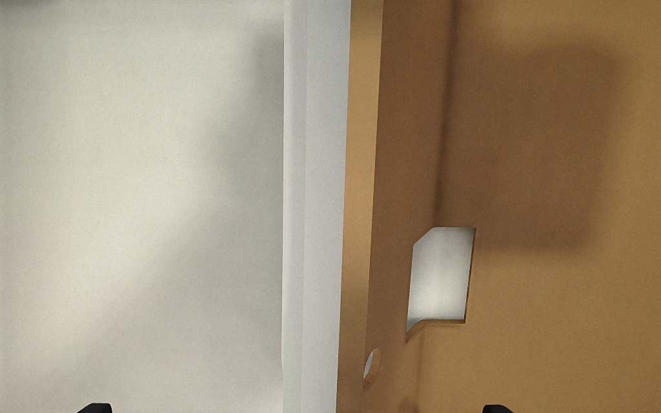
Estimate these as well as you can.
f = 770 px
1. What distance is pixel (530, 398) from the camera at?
28.0 cm
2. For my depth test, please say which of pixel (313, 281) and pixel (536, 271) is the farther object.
pixel (536, 271)
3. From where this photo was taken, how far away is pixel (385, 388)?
24.7 cm
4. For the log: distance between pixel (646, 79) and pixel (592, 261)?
6.2 cm
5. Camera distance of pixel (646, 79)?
23.2 cm
